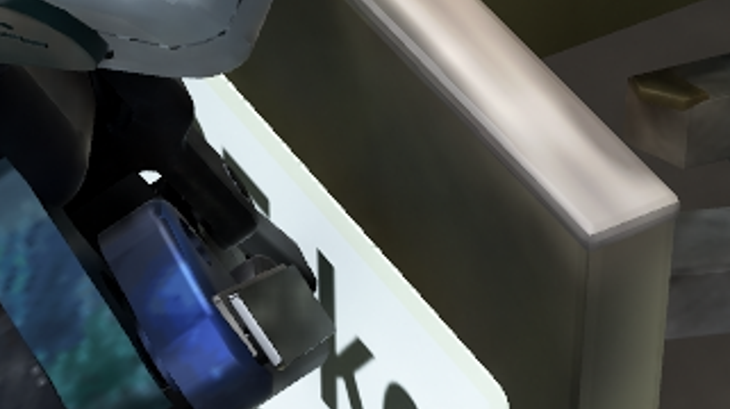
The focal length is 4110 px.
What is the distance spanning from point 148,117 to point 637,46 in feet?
1.782

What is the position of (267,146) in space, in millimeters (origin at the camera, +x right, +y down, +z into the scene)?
(-12, -7, 515)

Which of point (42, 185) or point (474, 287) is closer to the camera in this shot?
point (42, 185)

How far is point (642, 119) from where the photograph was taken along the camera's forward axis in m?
0.944

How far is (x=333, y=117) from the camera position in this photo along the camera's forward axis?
1.624 feet

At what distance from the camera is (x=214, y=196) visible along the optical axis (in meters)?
0.467

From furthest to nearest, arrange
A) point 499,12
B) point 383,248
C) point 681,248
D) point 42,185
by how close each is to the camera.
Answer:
point 499,12
point 681,248
point 383,248
point 42,185

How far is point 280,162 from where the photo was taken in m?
0.513

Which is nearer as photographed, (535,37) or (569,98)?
(569,98)

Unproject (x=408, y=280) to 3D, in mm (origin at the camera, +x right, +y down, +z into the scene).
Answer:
(5, 9, 492)

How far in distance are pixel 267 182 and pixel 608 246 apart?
81 mm

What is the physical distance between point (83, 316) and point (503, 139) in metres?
0.065

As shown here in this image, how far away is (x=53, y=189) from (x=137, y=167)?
0.044 metres

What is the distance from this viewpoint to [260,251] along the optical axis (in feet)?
1.630

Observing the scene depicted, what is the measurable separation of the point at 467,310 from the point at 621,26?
51.7 cm

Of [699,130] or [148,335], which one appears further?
[699,130]

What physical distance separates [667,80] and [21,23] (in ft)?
2.050

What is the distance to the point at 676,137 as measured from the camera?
37.01 inches

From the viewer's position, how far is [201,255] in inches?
16.69

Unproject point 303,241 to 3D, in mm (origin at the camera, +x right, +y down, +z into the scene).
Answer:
(-8, 5, 515)

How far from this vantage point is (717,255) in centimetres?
89.5

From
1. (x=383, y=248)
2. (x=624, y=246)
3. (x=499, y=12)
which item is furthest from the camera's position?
(x=499, y=12)

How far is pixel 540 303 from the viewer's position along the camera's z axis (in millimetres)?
462
